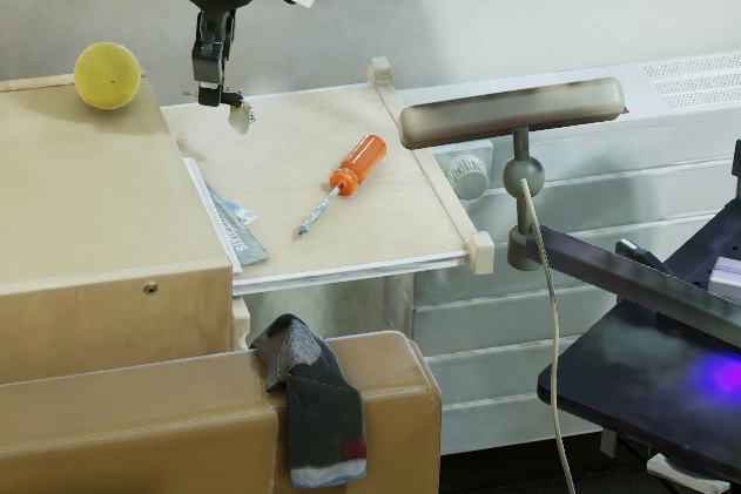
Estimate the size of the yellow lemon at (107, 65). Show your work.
Real span ≈ 6.9 cm
Edges: (107, 42), (107, 109)
Span in pixels = 109 - 42 = 67 px
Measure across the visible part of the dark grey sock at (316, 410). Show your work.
Real span ≈ 16.8 cm
Edges: (287, 313), (339, 484)
Span in pixels = √((339 - 287)² + (484 - 313)²) = 179 px
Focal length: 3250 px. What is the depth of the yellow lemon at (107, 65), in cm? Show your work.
Depth = focal length · real span / span in pixels = 3250 · 6.9 / 67 = 334.7 cm
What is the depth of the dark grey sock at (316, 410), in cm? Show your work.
Depth = focal length · real span / span in pixels = 3250 · 16.8 / 179 = 305.0 cm
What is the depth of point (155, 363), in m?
3.077
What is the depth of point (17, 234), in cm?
317.3
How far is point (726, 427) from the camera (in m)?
2.960
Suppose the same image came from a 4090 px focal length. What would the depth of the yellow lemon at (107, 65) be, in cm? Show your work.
Depth = focal length · real span / span in pixels = 4090 · 6.9 / 67 = 421.2 cm
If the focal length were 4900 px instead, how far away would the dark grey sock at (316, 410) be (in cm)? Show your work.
Depth = focal length · real span / span in pixels = 4900 · 16.8 / 179 = 459.9 cm
